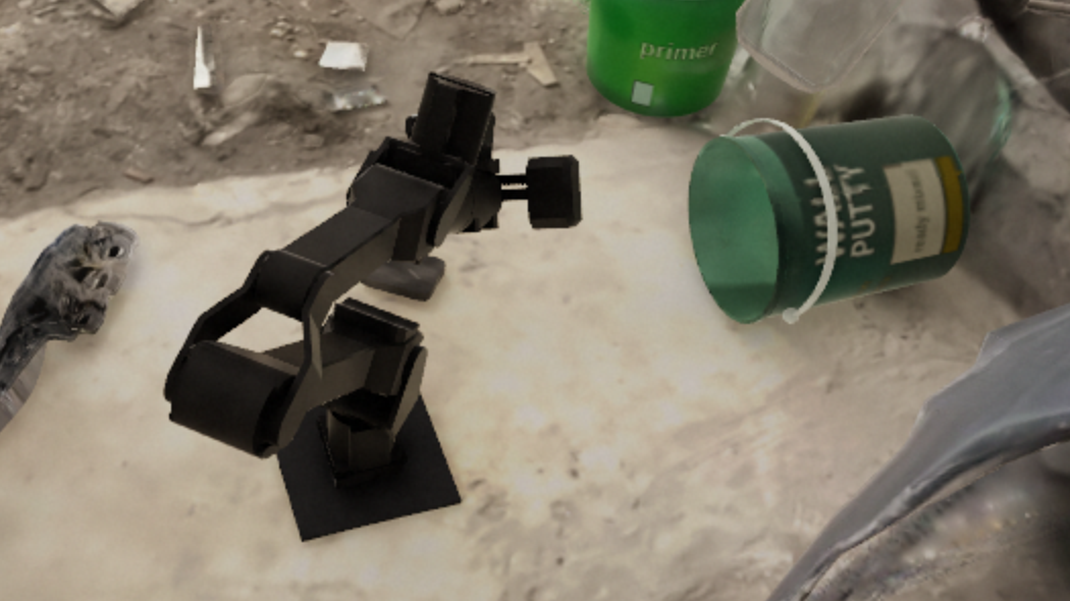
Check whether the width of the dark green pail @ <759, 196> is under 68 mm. no
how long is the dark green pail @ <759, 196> 264 mm
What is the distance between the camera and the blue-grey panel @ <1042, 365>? 928 mm
